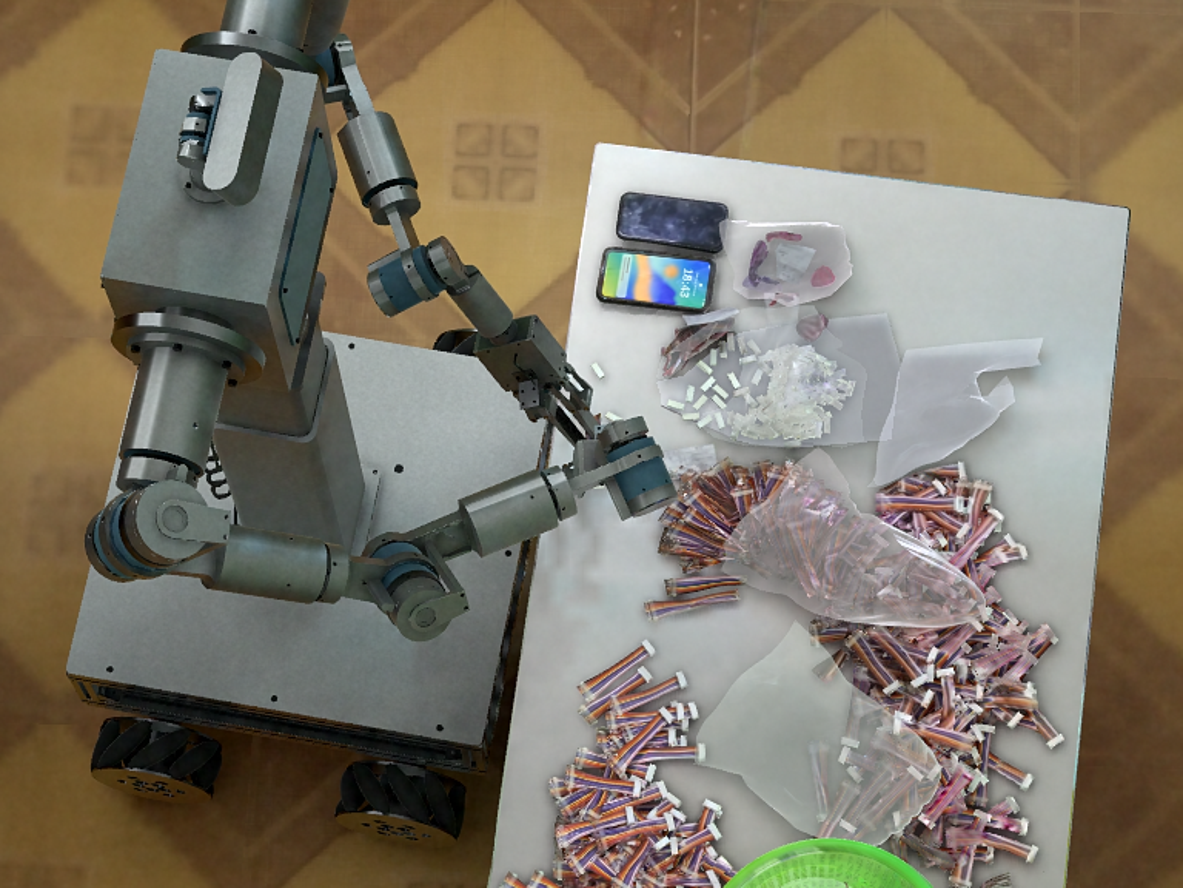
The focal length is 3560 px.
Ignore everything else; how wide is the clear plastic bag at column 774, row 708? Tell me briefly.
About 0.18 m.
The clear plastic bag at column 774, row 708 — how long is it? Tell me briefly.
It's 0.27 m long.
Report the depth value at the clear plastic bag at column 774, row 708. Tell me briefly.
The camera is 4.32 m from the clear plastic bag at column 774, row 708.
